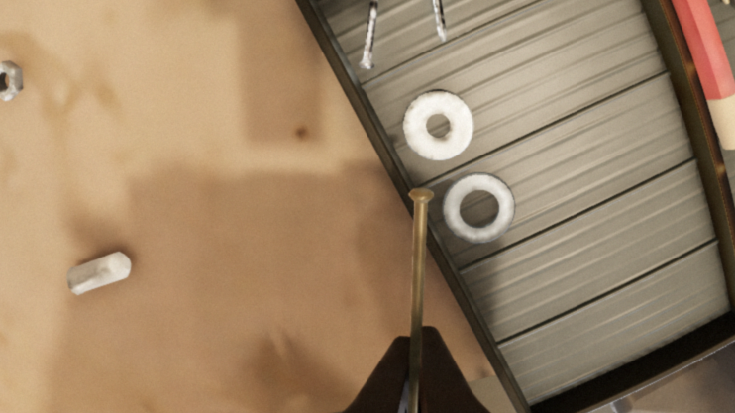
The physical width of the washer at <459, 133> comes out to 2 centimeters.
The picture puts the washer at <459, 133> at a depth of 13 centimeters.
